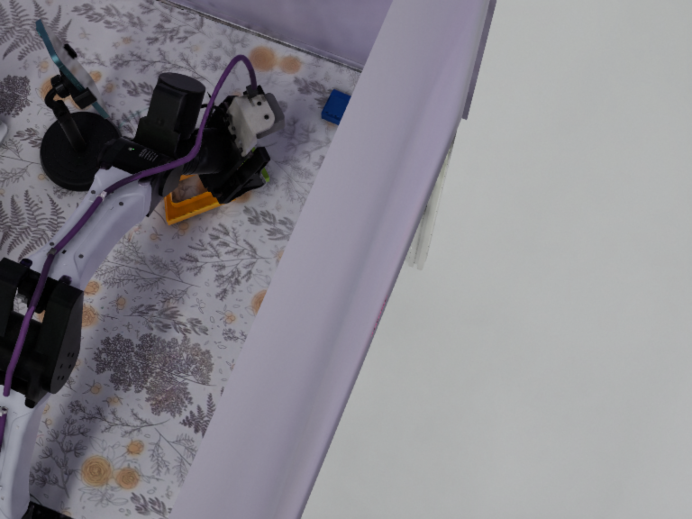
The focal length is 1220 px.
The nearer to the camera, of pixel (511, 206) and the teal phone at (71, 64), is the teal phone at (71, 64).
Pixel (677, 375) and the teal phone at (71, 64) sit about 1.4 metres from each other.
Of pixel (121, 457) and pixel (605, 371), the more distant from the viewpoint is pixel (605, 371).
